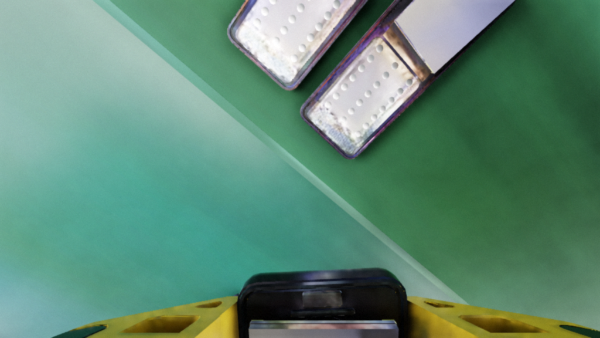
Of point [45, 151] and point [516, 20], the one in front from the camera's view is point [516, 20].
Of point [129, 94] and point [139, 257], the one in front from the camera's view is point [129, 94].
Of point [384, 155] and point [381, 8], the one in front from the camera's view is point [381, 8].
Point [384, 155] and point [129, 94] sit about 0.16 meters from each other.
